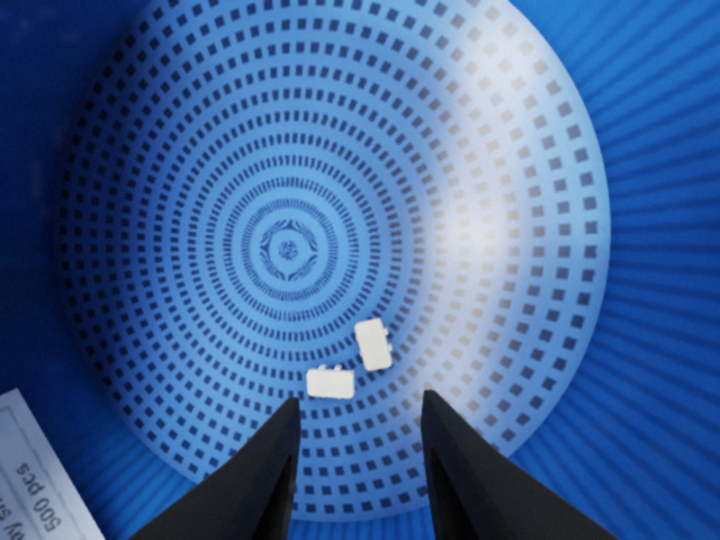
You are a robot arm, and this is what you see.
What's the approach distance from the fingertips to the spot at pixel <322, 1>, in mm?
125
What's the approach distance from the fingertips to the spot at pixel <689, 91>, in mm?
49
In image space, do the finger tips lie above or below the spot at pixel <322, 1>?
below
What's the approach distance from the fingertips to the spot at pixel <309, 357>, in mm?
74
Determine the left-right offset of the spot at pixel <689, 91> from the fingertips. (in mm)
right 105
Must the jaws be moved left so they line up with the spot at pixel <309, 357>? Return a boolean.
true
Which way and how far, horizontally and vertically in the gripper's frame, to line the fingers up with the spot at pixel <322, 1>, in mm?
left 18, up 126
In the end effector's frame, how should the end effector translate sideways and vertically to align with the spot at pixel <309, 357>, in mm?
left 26, down 36
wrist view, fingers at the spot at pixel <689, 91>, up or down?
up
